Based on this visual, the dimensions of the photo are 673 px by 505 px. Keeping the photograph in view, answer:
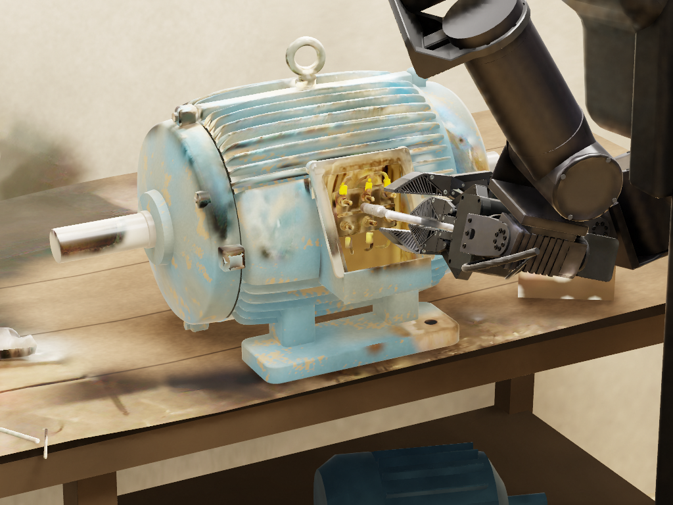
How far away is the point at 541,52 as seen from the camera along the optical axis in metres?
1.911

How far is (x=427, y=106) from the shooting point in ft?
8.396

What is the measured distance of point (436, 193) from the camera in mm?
2342

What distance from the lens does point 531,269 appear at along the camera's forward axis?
2033 mm

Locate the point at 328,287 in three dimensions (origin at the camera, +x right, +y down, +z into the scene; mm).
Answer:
(-10, 42, 2456)

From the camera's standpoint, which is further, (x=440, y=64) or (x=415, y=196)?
(x=415, y=196)

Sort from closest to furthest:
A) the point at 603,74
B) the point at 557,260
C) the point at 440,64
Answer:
the point at 440,64, the point at 557,260, the point at 603,74

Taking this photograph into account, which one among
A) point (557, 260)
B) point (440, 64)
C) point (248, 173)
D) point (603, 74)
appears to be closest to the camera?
point (440, 64)

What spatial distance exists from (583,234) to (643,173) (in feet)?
0.775

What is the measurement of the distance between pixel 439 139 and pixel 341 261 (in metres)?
0.238

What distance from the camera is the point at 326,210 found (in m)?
2.415

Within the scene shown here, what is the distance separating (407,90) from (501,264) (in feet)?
1.983

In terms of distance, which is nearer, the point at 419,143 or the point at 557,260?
the point at 557,260

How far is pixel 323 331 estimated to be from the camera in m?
2.565

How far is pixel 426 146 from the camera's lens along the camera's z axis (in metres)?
2.537

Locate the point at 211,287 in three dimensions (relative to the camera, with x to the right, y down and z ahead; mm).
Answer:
(-150, 42, 2456)

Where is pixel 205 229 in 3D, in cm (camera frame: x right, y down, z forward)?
(-15.6, -2.7, 243.1)

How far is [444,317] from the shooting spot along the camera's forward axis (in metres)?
2.598

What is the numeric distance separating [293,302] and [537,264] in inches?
21.12

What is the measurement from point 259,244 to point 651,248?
471mm

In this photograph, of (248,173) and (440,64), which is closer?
(440,64)

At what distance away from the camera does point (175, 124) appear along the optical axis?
2494 mm
